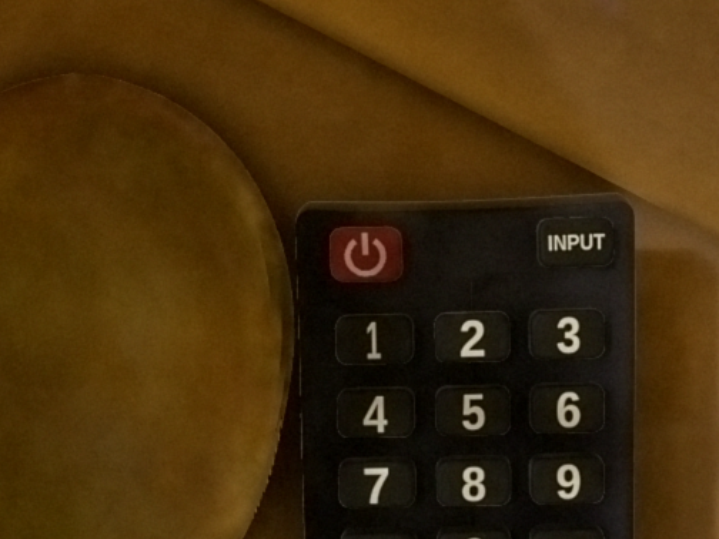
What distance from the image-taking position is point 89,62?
0.140 metres

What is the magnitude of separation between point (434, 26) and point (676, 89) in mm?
34

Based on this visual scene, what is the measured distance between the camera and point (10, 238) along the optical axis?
0.128m

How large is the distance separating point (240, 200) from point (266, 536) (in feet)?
0.176

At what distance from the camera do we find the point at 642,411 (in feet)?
0.486

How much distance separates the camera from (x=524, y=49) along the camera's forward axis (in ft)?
0.370

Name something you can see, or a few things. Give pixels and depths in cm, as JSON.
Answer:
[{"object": "wooden spoon", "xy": [113, 486], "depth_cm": 13.0}, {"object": "black tv remote", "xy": [460, 350], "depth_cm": 10.7}]

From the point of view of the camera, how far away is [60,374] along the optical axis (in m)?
0.131

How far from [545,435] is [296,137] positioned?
0.208 feet

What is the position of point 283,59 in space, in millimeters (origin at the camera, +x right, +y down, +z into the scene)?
(-12, -33, 144)

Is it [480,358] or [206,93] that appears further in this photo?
[206,93]

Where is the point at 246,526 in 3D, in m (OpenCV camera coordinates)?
(-0.016, 0.037, 0.129)

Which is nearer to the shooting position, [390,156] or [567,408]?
[567,408]

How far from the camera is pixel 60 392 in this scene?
13.0 centimetres

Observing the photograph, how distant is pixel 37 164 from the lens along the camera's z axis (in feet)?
0.418

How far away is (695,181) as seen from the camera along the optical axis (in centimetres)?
13.0
